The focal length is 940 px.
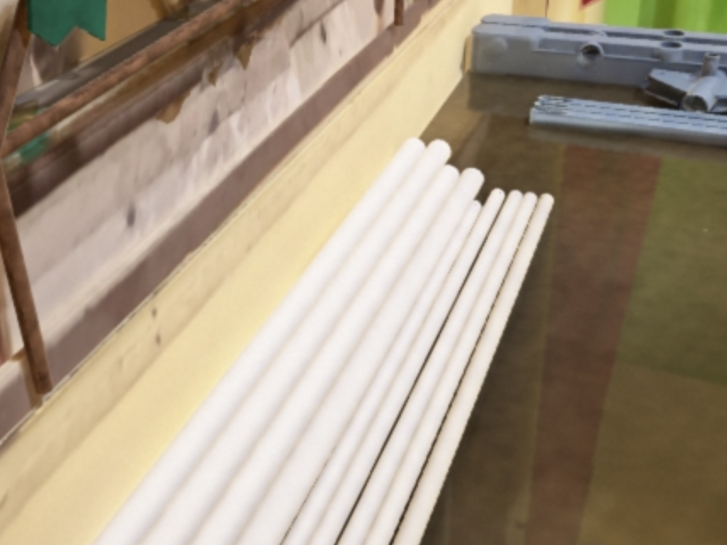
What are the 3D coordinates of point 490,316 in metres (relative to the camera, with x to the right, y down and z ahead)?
(0.085, 0.030, 0.634)

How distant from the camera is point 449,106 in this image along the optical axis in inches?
39.02

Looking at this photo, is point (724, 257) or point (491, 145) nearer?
point (724, 257)

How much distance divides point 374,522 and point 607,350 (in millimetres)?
222

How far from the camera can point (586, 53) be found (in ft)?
3.369

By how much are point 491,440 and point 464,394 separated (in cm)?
3.2

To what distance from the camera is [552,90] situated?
102.3cm

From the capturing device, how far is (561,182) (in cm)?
83.0

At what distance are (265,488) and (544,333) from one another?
234mm

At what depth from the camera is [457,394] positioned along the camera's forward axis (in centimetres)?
56.2

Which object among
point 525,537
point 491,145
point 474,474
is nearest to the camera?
point 525,537

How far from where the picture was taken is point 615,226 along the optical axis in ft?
2.491

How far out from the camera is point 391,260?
680 mm

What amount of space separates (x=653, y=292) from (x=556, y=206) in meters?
0.143

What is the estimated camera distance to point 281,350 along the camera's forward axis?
58.6 centimetres

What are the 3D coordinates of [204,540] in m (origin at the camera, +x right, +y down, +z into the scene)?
(-0.077, 0.130, 0.452)

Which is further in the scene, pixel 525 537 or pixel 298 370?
pixel 298 370
